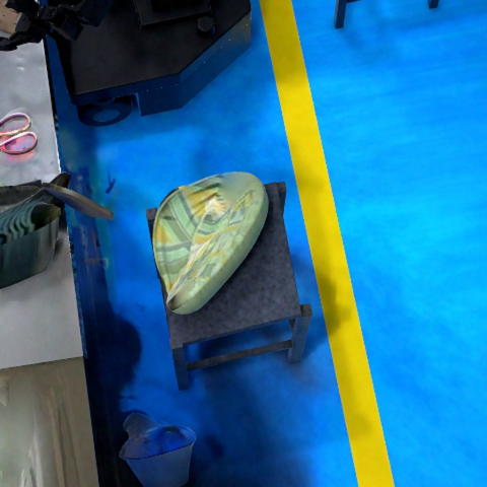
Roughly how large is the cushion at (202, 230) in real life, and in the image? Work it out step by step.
True size ~ 38.8 cm
Endpoints: (162, 281), (248, 173)
Size in the image = sqrt((248 - 162)**2 + (281 - 173)**2) = 138 px
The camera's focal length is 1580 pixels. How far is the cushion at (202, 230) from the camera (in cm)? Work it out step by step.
Depth = focal length * true size / size in the image = 1580 * 38.8 / 138 = 444.2 cm
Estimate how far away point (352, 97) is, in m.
5.050
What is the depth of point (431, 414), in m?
4.708
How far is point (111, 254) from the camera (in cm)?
482.7
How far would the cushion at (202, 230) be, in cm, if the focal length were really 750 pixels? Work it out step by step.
Depth = focal length * true size / size in the image = 750 * 38.8 / 138 = 210.9 cm
